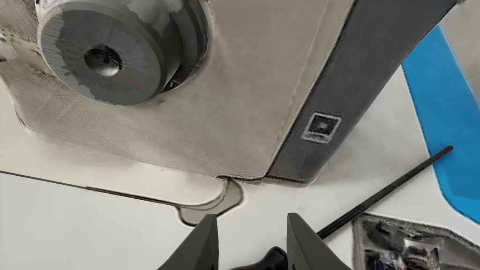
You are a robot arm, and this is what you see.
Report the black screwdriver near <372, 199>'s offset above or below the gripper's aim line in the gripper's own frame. It's 6.3 cm down.
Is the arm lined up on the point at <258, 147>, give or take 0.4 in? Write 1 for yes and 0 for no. 0
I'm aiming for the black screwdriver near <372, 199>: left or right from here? Right, that's it.
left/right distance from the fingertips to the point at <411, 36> Maybe 6.5 cm to the right.
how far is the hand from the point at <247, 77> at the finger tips 7.5 cm from the fingertips.
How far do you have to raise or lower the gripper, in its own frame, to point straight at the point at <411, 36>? Go 4.5 cm up.
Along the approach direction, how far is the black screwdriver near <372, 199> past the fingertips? It's 9.7 cm.
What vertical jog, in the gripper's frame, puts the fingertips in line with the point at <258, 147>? Move the gripper 2.3 cm down.
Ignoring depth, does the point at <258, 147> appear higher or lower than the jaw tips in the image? In the image, the point at <258, 147> appears higher than the jaw tips.
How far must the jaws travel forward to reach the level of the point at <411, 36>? 6.4 cm forward.
